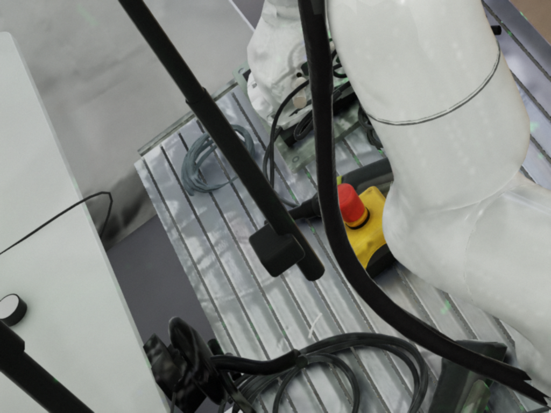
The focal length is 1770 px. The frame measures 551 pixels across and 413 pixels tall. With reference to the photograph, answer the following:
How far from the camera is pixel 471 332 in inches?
74.43

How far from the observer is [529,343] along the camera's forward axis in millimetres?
1466

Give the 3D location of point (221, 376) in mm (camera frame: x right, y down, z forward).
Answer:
(-58, 184, 1921)

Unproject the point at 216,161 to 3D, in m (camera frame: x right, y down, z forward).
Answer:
(-0.077, -0.059, 2.296)

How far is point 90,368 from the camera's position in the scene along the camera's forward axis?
2.004m

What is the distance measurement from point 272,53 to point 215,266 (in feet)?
0.901

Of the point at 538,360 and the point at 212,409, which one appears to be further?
the point at 212,409

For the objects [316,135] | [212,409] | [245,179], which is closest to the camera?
[316,135]

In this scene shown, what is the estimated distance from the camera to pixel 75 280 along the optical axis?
83.37 inches

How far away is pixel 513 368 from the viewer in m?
1.463

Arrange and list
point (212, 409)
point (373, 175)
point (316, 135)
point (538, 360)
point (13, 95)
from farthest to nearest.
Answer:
point (212, 409) → point (13, 95) → point (373, 175) → point (538, 360) → point (316, 135)

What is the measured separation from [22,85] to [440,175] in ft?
4.086

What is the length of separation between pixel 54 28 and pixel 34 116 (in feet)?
2.929

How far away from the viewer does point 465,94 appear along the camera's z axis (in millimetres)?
1261

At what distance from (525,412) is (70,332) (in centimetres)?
59.4

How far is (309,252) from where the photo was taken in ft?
6.152

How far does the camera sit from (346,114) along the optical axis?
7.223 ft

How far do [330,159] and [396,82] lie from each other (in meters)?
0.121

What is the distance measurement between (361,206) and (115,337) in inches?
12.49

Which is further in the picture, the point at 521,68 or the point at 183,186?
the point at 183,186

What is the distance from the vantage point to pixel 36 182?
2287 mm

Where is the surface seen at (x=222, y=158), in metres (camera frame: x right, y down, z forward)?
(-0.069, -0.062, 2.293)

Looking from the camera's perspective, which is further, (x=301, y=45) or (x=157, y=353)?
(x=301, y=45)
